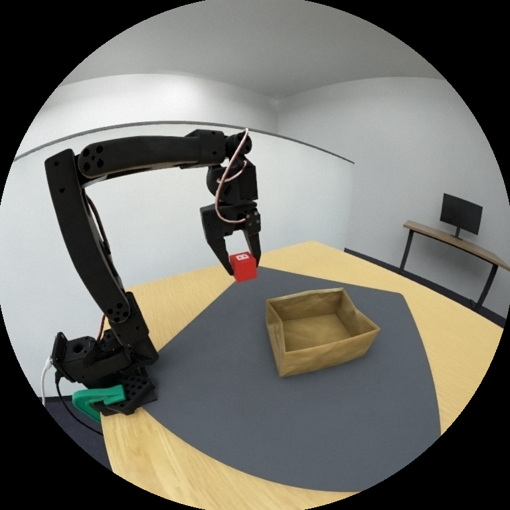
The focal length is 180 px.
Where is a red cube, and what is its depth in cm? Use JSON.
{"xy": [240, 264], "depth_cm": 23.1}
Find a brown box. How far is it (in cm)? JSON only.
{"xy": [298, 334], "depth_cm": 24.4}
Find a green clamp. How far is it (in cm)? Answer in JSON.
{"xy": [108, 395], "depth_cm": 10.0}
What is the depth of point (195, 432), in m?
0.107
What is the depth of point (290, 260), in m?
0.500
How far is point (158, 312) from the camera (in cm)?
28.0
